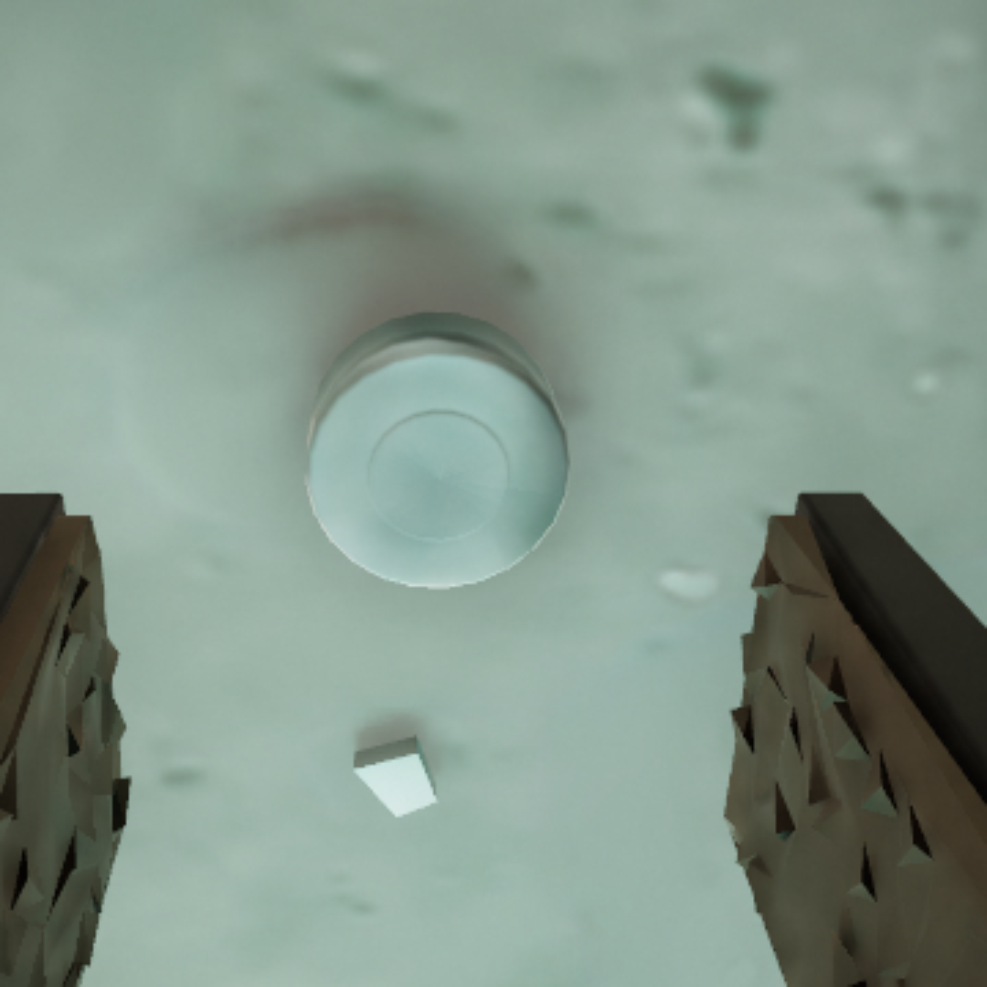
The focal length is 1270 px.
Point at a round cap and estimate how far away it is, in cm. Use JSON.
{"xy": [401, 472], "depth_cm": 10.8}
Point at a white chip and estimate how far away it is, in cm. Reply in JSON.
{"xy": [398, 790], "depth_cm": 13.2}
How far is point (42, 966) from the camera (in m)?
0.065
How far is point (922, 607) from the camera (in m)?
0.067
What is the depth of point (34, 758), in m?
0.066
